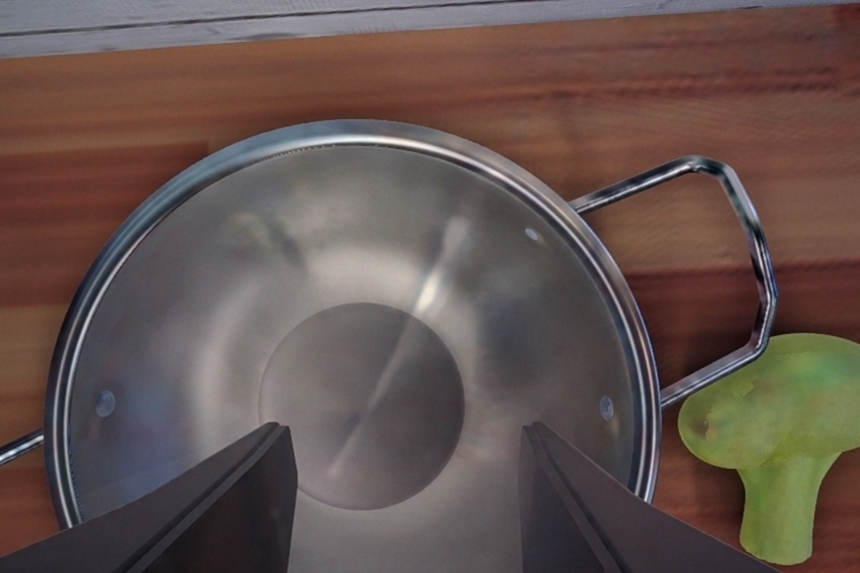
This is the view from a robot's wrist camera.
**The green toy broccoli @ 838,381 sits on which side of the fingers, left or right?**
The side of the gripper that the green toy broccoli @ 838,381 is on is the right.

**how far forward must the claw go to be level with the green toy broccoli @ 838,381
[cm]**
The forward offset of the green toy broccoli @ 838,381 from the gripper's fingertips along the gripper's axis is 3.1cm.

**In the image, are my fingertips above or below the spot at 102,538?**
The fingertips appear above the spot at 102,538 in the image.

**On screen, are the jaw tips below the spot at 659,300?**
Yes.

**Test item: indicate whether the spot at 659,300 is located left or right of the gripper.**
To bring the tool in line with the spot at 659,300, nudge it right.

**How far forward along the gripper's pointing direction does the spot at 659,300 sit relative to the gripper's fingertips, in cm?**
Counting only the direction the gripper points, the spot at 659,300 is ahead of the jaw tips by 5.7cm.

